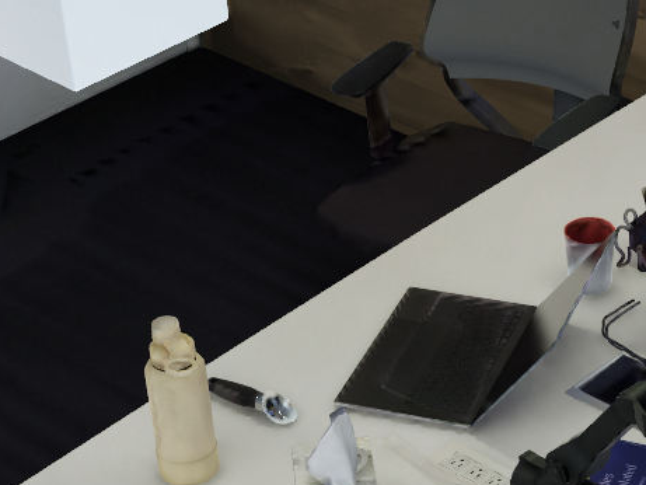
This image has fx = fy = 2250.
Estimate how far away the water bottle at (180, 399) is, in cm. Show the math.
Real size ≈ 8.9 cm
Endpoints: (150, 404), (210, 396)
Size in the image = √((210 - 150)² + (404 - 396)²) = 61 px
Distance from the camera = focal length · real size / size in the image = 2250 · 8.9 / 61 = 328.3 cm
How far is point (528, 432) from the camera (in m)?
3.479
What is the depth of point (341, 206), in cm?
457.0
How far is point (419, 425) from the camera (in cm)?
350.0
